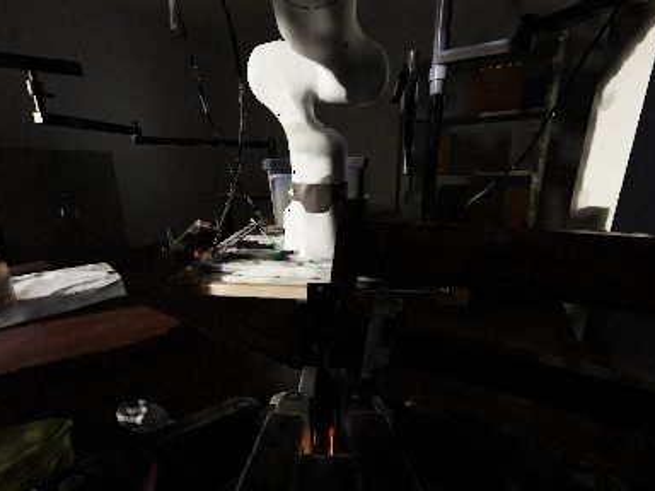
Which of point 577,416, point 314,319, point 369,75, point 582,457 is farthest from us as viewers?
point 577,416

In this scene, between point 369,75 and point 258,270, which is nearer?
point 369,75

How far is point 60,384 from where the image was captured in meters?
0.317

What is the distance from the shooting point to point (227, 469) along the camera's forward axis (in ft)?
0.327

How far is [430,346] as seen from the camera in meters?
0.311

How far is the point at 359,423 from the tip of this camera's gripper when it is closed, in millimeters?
77

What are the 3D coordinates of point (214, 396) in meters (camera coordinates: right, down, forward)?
(-0.122, 0.161, 0.301)

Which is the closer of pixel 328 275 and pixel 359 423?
pixel 359 423

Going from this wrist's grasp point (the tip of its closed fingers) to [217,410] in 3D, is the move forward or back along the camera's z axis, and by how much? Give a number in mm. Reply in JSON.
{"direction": "back", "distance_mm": 54}

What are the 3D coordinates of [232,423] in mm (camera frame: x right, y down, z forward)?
(-32, 59, 93)

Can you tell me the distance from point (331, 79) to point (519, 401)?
1.483 meters

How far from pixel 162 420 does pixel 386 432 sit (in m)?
0.285

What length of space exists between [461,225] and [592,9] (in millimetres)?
493

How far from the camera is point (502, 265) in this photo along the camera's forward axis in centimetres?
29.3

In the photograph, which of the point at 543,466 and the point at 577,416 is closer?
the point at 543,466

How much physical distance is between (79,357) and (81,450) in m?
0.169

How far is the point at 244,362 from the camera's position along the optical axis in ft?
1.165

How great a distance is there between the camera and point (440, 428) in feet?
0.292

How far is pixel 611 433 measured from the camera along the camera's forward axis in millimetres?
1113

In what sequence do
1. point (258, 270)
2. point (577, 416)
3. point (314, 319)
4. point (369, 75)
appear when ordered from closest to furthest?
point (314, 319) < point (369, 75) < point (258, 270) < point (577, 416)

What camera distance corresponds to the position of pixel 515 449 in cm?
7.5

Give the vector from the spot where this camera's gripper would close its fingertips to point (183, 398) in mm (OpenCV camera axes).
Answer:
(-152, 87, 148)

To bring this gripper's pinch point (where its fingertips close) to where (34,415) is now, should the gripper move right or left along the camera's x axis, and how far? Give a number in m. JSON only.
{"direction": "left", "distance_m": 0.290}

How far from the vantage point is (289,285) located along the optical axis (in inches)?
21.95

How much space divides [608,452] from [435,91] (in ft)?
4.497

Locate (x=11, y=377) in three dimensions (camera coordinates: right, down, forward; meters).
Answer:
(-0.376, 0.156, 0.327)

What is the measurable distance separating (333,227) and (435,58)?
1.552 feet
